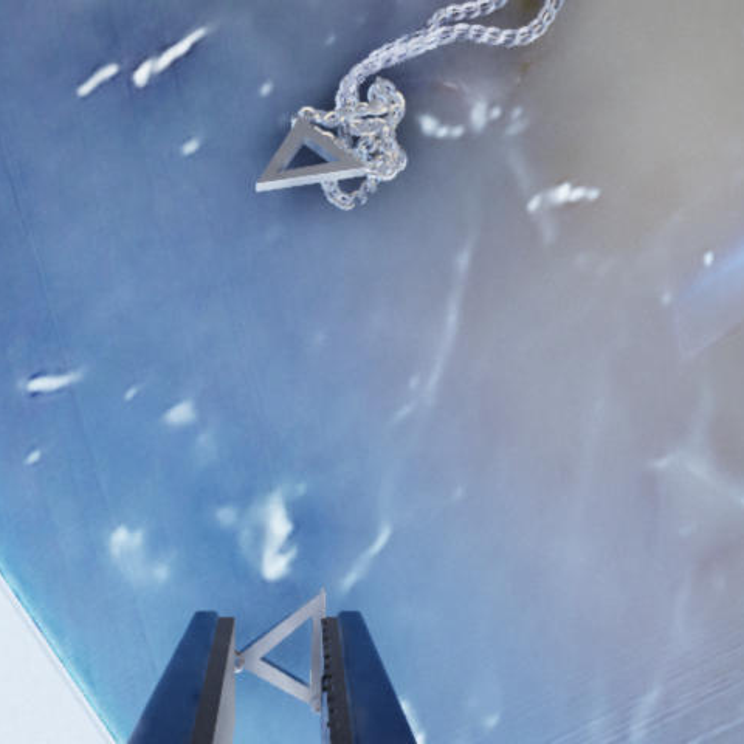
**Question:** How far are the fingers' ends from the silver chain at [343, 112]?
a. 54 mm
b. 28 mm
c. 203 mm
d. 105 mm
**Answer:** d

